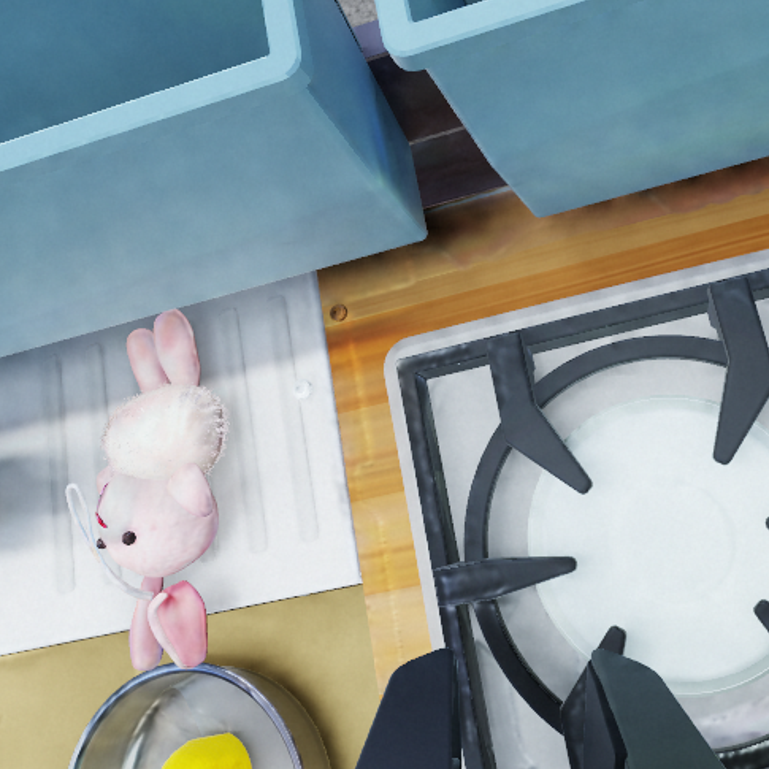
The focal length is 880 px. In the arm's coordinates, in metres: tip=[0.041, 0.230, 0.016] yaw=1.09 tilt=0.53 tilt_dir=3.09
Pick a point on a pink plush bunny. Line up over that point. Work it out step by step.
Pink plush bunny: at (172, 452)
Where the gripper would land: (578, 637)
Gap right in the image ≈ -0.122 m
Gap up in the image ≈ 0.052 m
Image right, in the arm's axes = (cos(yaw), sin(yaw)) = (cos(1.09), sin(1.09)) = (0.462, 0.887)
Image up, in the arm's axes = (-sin(yaw), cos(yaw)) = (-0.887, 0.462)
Move = gap right × image right + gap up × image up = -0.122 × (0.462, 0.887) + 0.052 × (-0.887, 0.462) = (-0.102, -0.084) m
Target = tip + move = (0.041, 0.230) + (-0.102, -0.084) = (-0.061, 0.146) m
Distance to move = √((-0.102)² + (-0.084)²) = 0.132 m
Already lined up (within 0.02 m)? 0.132 ≥ 0.02, so no
